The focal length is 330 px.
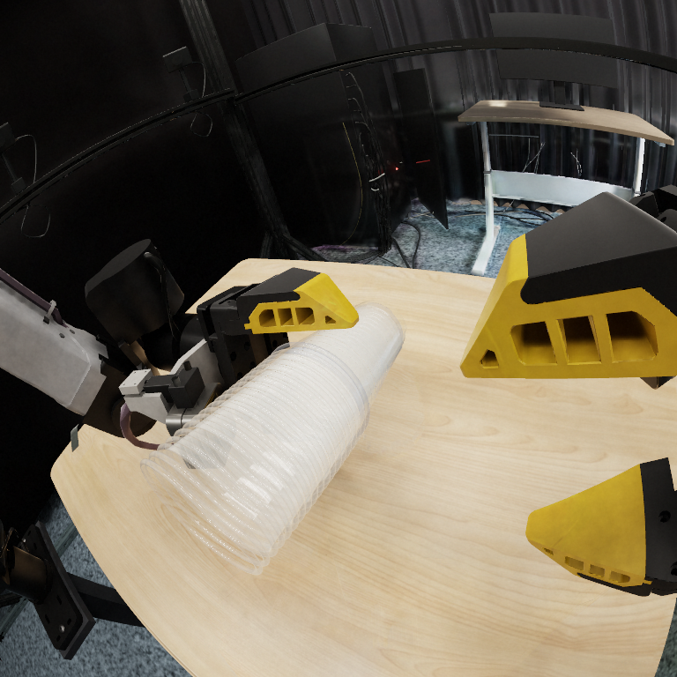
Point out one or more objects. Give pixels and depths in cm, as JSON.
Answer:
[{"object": "clear plastic cup", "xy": [350, 353], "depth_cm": 18.0}]

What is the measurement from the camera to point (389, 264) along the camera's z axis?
166.4 centimetres

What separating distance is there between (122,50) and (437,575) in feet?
6.24

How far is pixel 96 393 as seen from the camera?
8.45 inches

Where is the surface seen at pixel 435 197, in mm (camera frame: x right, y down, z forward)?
(558, -810, 1742)

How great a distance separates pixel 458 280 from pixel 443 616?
1.389 feet

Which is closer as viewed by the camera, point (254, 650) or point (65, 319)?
point (254, 650)

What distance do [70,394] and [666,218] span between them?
333 millimetres

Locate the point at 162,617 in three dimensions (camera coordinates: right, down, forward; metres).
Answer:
(-0.173, 0.274, 0.214)

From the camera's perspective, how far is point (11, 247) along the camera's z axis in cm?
75.7

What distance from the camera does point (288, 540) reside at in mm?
263

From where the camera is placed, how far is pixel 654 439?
0.710ft

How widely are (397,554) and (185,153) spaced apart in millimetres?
1770

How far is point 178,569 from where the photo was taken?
25.4 centimetres

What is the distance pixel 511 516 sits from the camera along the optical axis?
228 millimetres

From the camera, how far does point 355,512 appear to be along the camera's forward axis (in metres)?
0.27

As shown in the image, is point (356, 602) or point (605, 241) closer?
point (605, 241)

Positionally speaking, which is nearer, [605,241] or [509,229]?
[605,241]
